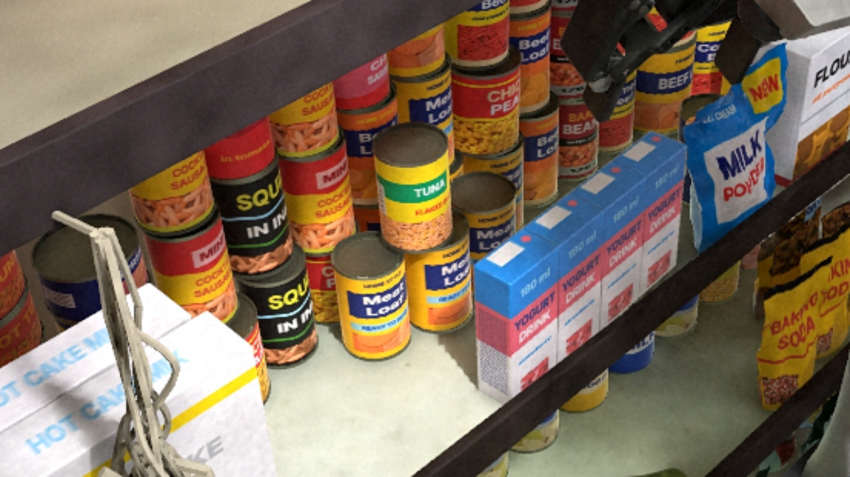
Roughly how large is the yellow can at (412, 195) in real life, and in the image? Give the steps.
Physical span ≈ 9.4 cm
Endpoints: (409, 121), (416, 253)
Span in pixels = sqrt((416 - 409)^2 + (253 - 121)^2) = 132 px
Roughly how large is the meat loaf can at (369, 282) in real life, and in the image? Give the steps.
Physical span ≈ 9.7 cm
Endpoints: (365, 230), (376, 361)
Span in pixels = sqrt((376 - 365)^2 + (361 - 230)^2) = 131 px
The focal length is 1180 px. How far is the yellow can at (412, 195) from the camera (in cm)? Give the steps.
Distance from the camera = focal length * physical span / span in pixels = 1180 * 9.4 / 132 = 84.0 cm
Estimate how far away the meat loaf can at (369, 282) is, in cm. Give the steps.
Distance from the camera = focal length * physical span / span in pixels = 1180 * 9.7 / 131 = 87.4 cm
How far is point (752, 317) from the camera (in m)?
1.318
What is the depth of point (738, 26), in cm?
66.1
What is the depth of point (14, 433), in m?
0.568
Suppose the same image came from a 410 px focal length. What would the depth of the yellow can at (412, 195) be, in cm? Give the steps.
Distance from the camera = focal length * physical span / span in pixels = 410 * 9.4 / 132 = 29.2 cm
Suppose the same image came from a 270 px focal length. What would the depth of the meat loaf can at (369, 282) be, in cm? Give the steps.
Distance from the camera = focal length * physical span / span in pixels = 270 * 9.7 / 131 = 20.0 cm
